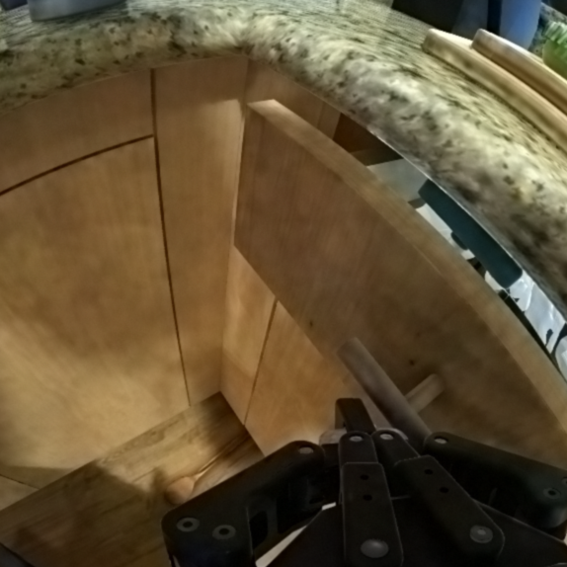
Measured from the camera, the spot at column 440, row 558 is 2.3 in away.
The real-world distance between the cabinet door near column 13, row 374 and the spot at column 440, row 558 is approximately 17.9 in.
The distance from the camera to the cabinet door near column 13, row 374 is 13.5 in.
